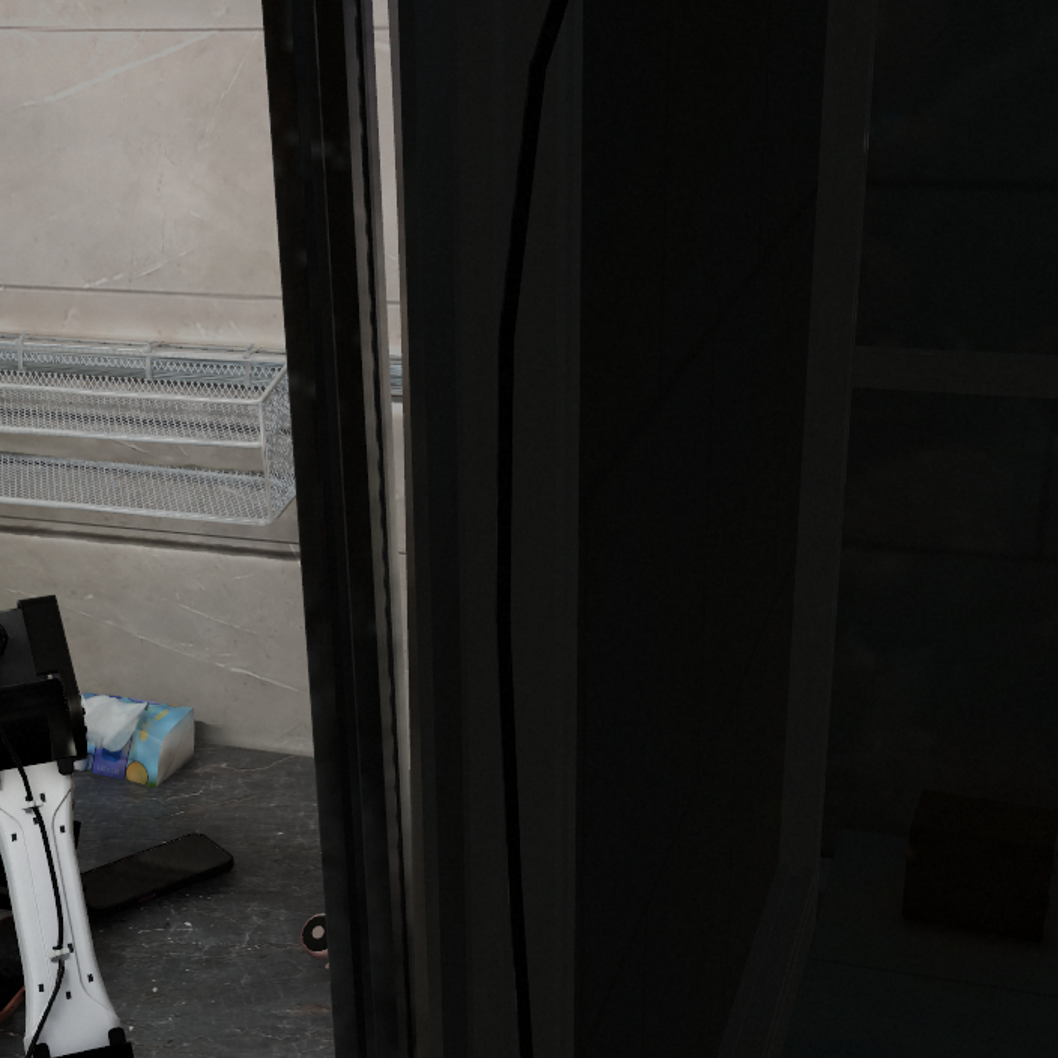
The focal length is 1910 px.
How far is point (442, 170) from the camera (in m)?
0.689
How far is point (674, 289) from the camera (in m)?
1.064
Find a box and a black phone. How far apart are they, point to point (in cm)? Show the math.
Box: pixel (983, 888), depth ≈ 163.1 cm
Black phone: pixel (152, 869), depth ≈ 178.9 cm
Gap in the image plane ≈ 72.5 cm
Depth gap = 178.9 - 163.1 = 15.8 cm
Distance = √(gap in the image plane² + depth gap²) = √(72.5² + 15.8²) = 74.2 cm
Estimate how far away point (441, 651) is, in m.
0.750
